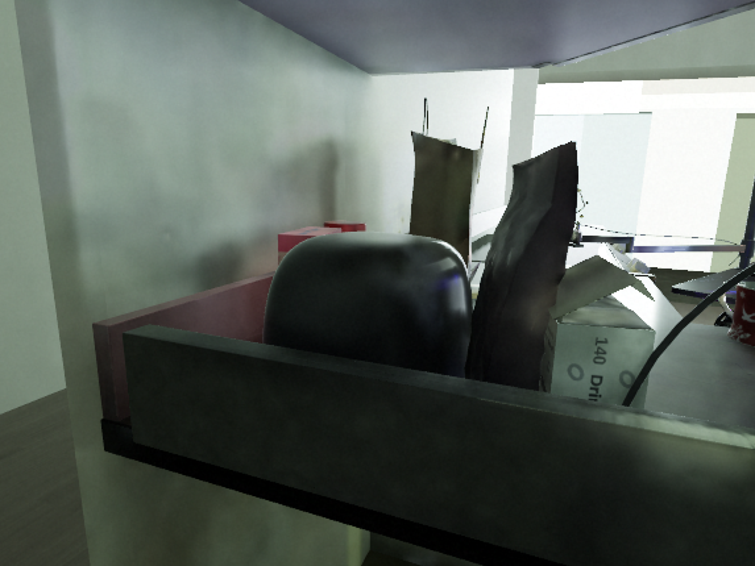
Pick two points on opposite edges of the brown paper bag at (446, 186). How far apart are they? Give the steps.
Real span ≈ 11.4 cm
Opposite edges: (414, 183), (475, 190)
Span in the image = √((475 − 414)² + (190 − 183)²) = 61 px
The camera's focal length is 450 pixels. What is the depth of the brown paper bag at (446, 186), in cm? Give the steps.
Depth = focal length × real span ÷ span in the image = 450 × 11.4 ÷ 61 = 84.1 cm
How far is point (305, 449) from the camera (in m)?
0.365
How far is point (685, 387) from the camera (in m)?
0.573
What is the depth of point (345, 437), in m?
0.349
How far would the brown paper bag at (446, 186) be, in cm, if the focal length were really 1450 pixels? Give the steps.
Depth = focal length × real span ÷ span in the image = 1450 × 11.4 ÷ 61 = 271.0 cm
